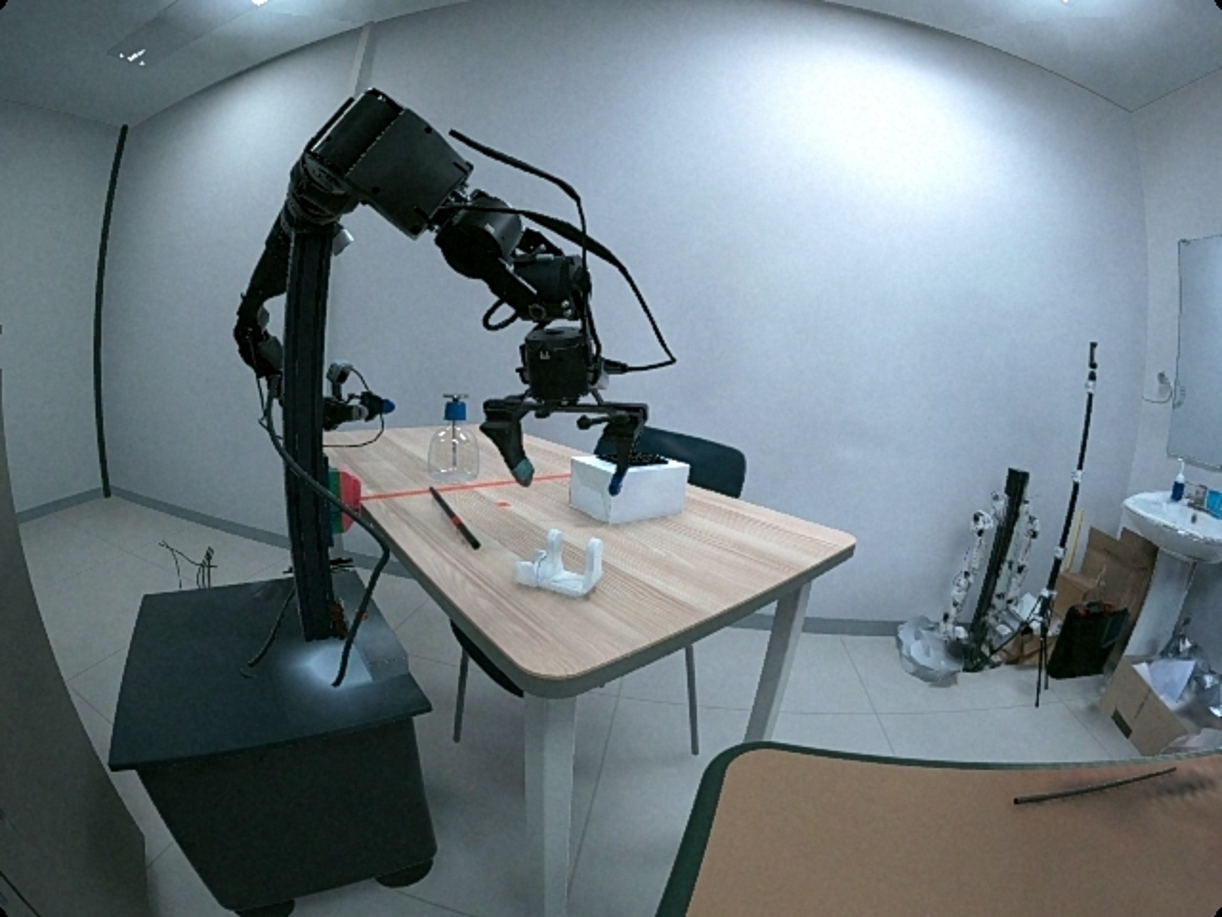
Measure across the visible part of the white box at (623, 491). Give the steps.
Actual size: about 18.4 cm
Opposite edges: (569, 490), (685, 493)
Size in pixels = sqrt((685 - 569)^2 + (493 - 490)^2) = 116 px
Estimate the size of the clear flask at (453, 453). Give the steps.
Actual size: about 11.3 cm
Opposite edges: (453, 420), (453, 484)
Size in pixels = 484 - 420 = 64 px
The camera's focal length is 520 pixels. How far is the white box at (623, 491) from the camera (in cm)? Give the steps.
Distance = focal length * actual size / size in pixels = 520 * 18.4 / 116 = 82.5 cm
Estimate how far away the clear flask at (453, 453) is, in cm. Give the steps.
Distance = focal length * actual size / size in pixels = 520 * 11.3 / 64 = 91.8 cm
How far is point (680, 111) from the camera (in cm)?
155.3
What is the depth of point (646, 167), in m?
1.614
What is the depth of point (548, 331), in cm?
47.1
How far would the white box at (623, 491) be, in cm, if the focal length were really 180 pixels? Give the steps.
Distance = focal length * actual size / size in pixels = 180 * 18.4 / 116 = 28.6 cm
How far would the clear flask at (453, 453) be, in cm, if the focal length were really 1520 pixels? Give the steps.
Distance = focal length * actual size / size in pixels = 1520 * 11.3 / 64 = 268.4 cm
